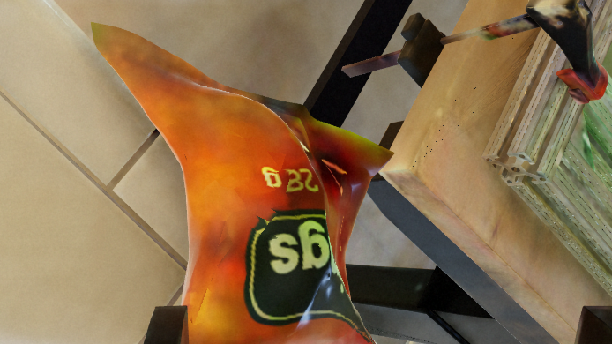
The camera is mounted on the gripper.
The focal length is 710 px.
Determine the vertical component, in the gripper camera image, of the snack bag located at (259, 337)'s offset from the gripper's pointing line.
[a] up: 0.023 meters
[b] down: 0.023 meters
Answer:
b
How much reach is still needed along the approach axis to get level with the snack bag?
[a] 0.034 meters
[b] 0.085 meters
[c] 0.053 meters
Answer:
a
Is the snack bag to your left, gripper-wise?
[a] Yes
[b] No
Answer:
a
